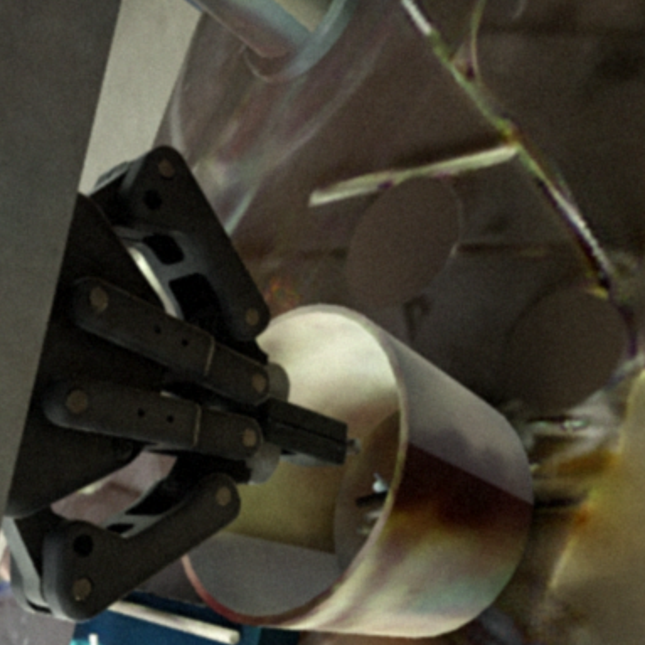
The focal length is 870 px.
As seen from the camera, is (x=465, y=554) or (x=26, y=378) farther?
(x=465, y=554)

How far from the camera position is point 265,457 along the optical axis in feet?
0.843

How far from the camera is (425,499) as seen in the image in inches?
10.03

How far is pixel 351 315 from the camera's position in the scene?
11.27 inches

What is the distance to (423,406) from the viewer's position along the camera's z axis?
10.32 inches

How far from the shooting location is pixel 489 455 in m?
0.286

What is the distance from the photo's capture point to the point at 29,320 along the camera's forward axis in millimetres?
125

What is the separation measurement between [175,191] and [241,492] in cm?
13.7

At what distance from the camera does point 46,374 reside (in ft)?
0.693

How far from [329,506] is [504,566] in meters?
0.092

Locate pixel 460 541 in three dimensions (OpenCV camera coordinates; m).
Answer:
(0.044, 0.069, 0.271)

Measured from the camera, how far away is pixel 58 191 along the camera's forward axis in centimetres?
13.1

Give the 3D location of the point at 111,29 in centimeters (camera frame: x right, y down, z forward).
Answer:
(-3.3, -4.5, 14.2)

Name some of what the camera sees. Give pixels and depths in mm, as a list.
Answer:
- thin rod (231, 637): 346 mm

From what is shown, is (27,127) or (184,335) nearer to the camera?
(27,127)

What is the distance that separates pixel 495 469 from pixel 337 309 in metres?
0.075

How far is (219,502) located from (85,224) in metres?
0.081

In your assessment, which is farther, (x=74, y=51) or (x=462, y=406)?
(x=462, y=406)
